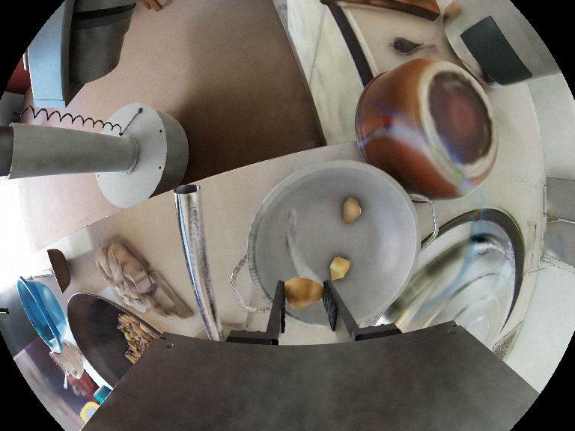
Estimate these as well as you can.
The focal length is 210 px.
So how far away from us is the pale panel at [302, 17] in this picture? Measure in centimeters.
50.3 cm.

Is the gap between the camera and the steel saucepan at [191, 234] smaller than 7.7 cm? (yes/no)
No.

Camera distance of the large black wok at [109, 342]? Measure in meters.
0.476 m.

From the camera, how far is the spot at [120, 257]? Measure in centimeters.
29.0 cm.

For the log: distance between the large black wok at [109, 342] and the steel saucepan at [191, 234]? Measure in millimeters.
767 mm.

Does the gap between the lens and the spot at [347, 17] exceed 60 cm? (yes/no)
No.

